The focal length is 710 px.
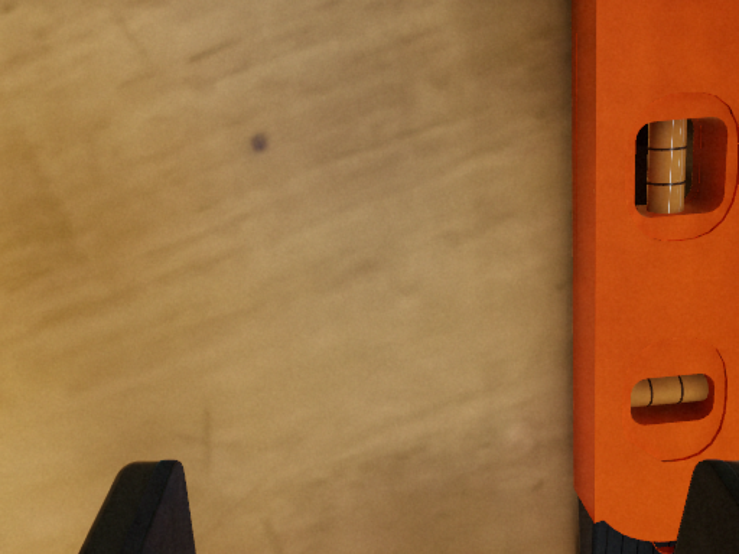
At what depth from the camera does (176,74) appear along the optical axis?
6.77 inches

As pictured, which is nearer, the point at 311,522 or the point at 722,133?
the point at 722,133

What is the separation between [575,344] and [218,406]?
98 millimetres

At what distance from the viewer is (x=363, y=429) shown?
0.651 feet

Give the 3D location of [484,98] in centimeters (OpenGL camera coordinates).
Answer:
(2.9, 4.4, -17.7)

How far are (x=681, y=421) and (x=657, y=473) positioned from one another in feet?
0.050

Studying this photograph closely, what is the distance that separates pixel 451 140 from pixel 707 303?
0.075 metres

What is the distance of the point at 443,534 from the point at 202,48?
5.88 inches

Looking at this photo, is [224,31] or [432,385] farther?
[432,385]

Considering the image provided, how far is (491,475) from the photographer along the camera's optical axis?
0.204 m

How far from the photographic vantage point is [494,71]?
0.574 ft

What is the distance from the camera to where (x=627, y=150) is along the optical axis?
0.539 feet

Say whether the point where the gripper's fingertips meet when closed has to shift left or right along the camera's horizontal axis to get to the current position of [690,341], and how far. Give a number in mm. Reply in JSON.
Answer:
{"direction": "right", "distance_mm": 72}

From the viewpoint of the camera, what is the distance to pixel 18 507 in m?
0.200

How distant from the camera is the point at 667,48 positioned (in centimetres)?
15.8

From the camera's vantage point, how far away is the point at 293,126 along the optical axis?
0.578 feet

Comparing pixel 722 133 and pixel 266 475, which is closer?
pixel 722 133

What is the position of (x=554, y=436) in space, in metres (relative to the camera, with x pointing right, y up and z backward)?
(0.053, -0.045, -0.202)

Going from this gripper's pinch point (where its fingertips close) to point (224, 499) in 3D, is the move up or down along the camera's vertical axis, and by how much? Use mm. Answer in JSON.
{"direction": "down", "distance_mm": 37}

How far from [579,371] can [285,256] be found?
0.084 m

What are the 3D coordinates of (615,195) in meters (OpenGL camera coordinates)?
(0.057, 0.019, -0.166)

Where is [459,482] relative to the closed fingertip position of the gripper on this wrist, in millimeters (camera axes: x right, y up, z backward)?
(18, -32, -118)

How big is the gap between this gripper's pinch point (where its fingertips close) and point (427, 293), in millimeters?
105

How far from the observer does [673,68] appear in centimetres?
15.9

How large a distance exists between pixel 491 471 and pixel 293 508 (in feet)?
0.190
